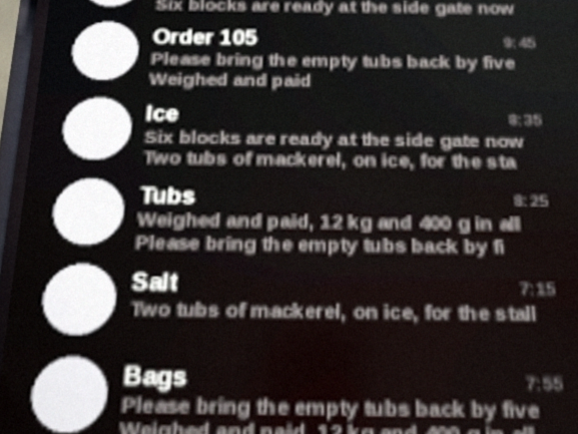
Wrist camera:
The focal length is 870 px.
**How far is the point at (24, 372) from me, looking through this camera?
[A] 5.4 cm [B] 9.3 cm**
[B] 9.3 cm

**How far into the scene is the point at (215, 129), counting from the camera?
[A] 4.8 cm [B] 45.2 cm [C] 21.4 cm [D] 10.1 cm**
[D] 10.1 cm

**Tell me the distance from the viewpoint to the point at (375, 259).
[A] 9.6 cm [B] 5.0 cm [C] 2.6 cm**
[A] 9.6 cm

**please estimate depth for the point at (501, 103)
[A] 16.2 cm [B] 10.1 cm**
[B] 10.1 cm

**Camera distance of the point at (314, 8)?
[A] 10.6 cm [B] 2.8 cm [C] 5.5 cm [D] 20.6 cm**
[A] 10.6 cm

